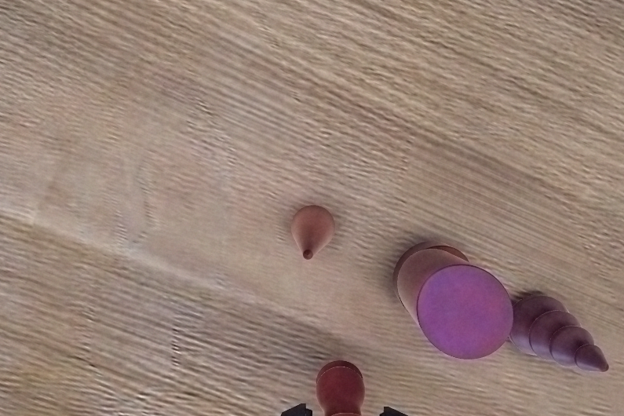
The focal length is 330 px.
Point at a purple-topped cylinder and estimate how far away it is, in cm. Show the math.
Pixel: (432, 293)
Endpoints: (433, 345), (473, 264)
Apparent size = √((473 − 433)² + (345 − 264)²) = 90 px
Actual size ≈ 3.7 cm
Depth = focal length × actual size ÷ apparent size = 330 × 3.7 ÷ 90 = 13.6 cm
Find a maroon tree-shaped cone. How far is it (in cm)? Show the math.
Pixel: (558, 337)
Endpoints: (553, 360), (569, 313)
Apparent size = √((569 − 553)² + (360 − 313)²) = 50 px
Actual size ≈ 2.6 cm
Depth = focal length × actual size ÷ apparent size = 330 × 2.6 ÷ 50 = 17.2 cm
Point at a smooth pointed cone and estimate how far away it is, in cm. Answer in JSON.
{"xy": [310, 239], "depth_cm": 12.4}
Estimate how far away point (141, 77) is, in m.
0.172
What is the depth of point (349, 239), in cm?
18.6
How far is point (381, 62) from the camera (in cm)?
17.3
